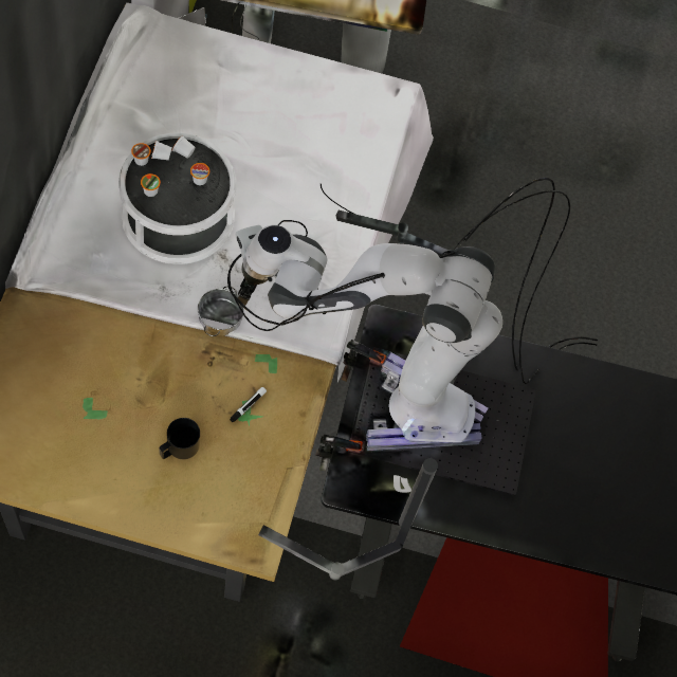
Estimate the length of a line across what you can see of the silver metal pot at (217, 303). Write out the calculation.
Real span: about 12.4 cm
Opposite edges: (208, 292), (228, 333)
Span in the image = sqrt((228 - 208)^2 + (333 - 292)^2) = 46 px
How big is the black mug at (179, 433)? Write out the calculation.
Real span: about 10.3 cm
Opposite edges: (179, 418), (179, 458)
Span in the image = 458 - 418 = 40 px
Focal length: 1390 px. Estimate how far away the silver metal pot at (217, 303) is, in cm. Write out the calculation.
Depth = focal length * real span / span in the image = 1390 * 12.4 / 46 = 374.7 cm
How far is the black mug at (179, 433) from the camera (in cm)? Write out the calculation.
Depth = focal length * real span / span in the image = 1390 * 10.3 / 40 = 357.9 cm
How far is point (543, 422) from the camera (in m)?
3.633
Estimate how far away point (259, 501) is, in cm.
347.9
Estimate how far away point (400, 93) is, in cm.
404.7
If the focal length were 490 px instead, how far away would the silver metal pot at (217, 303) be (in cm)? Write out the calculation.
Depth = focal length * real span / span in the image = 490 * 12.4 / 46 = 132.1 cm
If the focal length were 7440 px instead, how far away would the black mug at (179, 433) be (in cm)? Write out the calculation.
Depth = focal length * real span / span in the image = 7440 * 10.3 / 40 = 1915.8 cm
